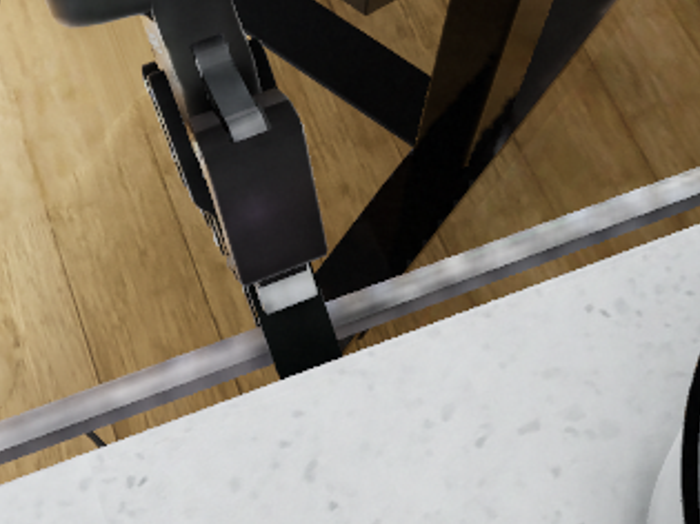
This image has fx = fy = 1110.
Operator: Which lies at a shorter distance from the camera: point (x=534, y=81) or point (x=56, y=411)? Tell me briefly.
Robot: Point (x=56, y=411), by the look of it.
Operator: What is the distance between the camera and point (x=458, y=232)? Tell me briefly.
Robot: About 4.3 ft from the camera.
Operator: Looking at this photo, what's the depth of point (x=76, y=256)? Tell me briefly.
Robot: Approximately 4.2 ft.
